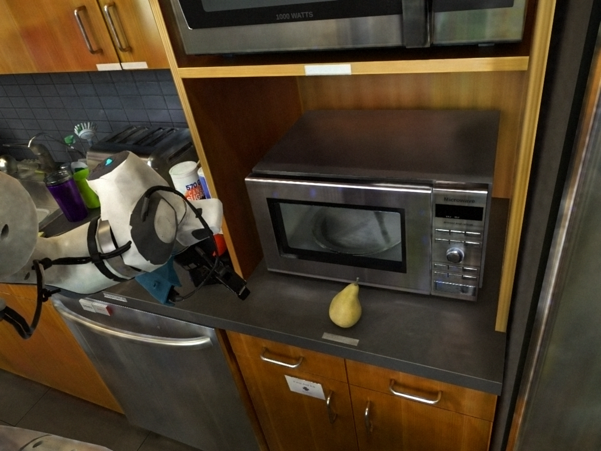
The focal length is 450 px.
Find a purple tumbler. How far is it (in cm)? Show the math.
Position in the image: (69, 190)
Edge pixels: (54, 171), (79, 221)
Apparent size = sqrt((79 - 54)**2 + (221 - 171)**2) = 56 px
Real size ~ 17.3 cm
Depth = focal length * real size / apparent size = 450 * 17.3 / 56 = 139.0 cm
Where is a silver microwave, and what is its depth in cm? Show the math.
Position in the image: (421, 183)
Edge pixels: (245, 179), (490, 206)
Apparent size = sqrt((490 - 245)**2 + (206 - 179)**2) = 246 px
Real size ~ 48.2 cm
Depth = focal length * real size / apparent size = 450 * 48.2 / 246 = 88.2 cm
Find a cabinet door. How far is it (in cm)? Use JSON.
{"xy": [15, 357], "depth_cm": 186.4}
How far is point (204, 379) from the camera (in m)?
1.23
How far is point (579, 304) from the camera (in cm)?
41.8
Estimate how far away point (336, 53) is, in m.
0.73
